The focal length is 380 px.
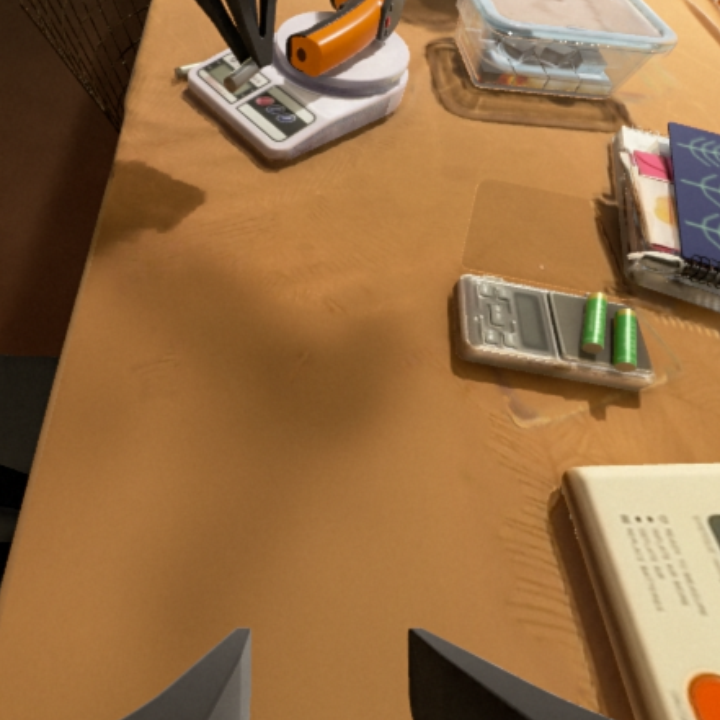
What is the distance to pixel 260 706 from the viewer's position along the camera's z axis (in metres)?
0.160

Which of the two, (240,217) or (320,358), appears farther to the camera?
(240,217)

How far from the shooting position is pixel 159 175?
26.8cm

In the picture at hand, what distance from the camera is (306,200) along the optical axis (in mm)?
295

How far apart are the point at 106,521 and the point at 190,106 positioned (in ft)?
1.134

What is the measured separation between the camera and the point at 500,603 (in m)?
0.208

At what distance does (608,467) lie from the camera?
0.736 feet

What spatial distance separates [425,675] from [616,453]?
23.7cm

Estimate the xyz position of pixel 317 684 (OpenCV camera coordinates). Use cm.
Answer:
(-2.4, 13.7, 17.0)

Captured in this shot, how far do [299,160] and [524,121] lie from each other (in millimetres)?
248

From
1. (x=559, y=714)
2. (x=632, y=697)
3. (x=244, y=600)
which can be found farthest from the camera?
(x=632, y=697)

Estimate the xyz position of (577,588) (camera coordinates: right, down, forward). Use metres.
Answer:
(0.098, 0.110, 0.223)

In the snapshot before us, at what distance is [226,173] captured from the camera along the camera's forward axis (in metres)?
0.286

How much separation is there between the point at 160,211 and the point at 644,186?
0.377 meters

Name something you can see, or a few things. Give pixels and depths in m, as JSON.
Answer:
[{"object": "clear food box", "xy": [583, 80], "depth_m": 0.437}]

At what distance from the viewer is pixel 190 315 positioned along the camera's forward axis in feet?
0.737

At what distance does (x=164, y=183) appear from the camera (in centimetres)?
26.5

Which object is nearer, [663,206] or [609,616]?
[609,616]
